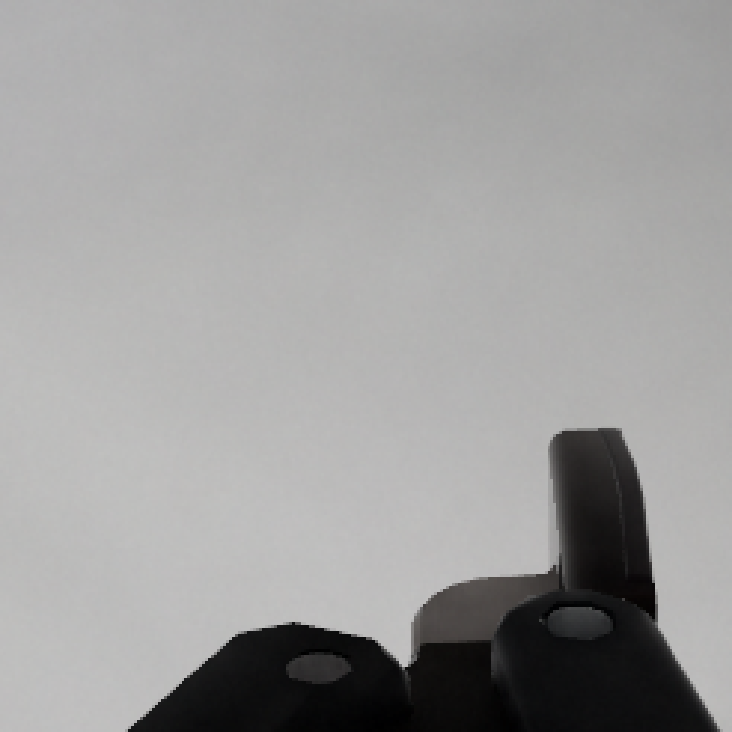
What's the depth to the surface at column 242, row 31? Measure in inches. The estimated depth of the surface at column 242, row 31 from the camera is 11.1 in.
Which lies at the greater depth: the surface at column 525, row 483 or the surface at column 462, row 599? Of the surface at column 525, row 483 and the surface at column 462, row 599, the one farther from the camera is the surface at column 525, row 483.
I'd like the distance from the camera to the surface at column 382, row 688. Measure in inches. The depth of the surface at column 382, row 688 is 4.5 in.
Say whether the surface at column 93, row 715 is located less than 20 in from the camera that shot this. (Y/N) Y
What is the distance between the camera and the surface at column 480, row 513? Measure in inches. Along the camera's viewing axis, the surface at column 480, row 513 is 12.3 in out.
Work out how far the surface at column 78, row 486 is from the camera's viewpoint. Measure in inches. Seen from the camera, the surface at column 78, row 486 lies at a depth of 12.3 in.
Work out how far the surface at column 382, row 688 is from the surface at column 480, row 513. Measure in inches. In the real scene, the surface at column 382, row 688 and the surface at column 480, row 513 are separated by 7.8 in, point to point.
